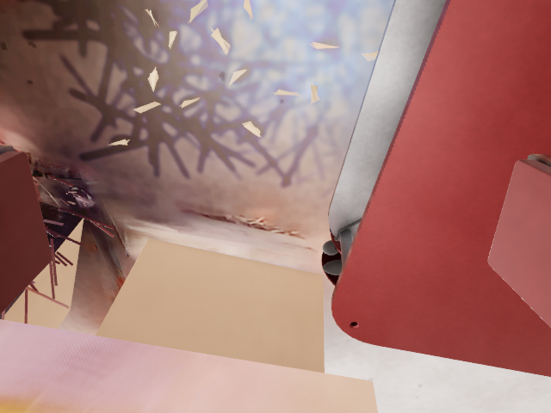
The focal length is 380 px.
From the camera's viewpoint, the farther of point x=279, y=343 and point x=441, y=194 is point x=279, y=343.
The picture puts point x=144, y=262 at a depth of 82.8 centimetres.
The camera sees point x=511, y=253 at a depth of 7.4 centimetres.
The distance between the lens and point x=529, y=224 is 6.9 centimetres.
The 3D distance between point x=441, y=194 and point x=179, y=342 comes to 54.0 centimetres.
In the real scene, point x=279, y=343 and point x=529, y=224 are separated by 72.0 centimetres, point to point.
The z-distance from the camera to point x=179, y=342 is 69.9 centimetres.
